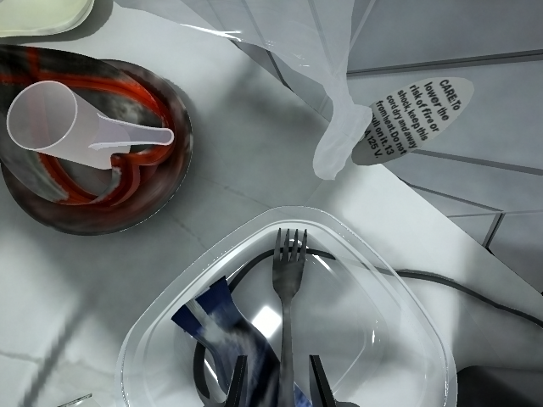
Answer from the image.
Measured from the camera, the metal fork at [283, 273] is six inches away.
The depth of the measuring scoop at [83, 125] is five inches.
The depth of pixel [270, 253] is six inches.
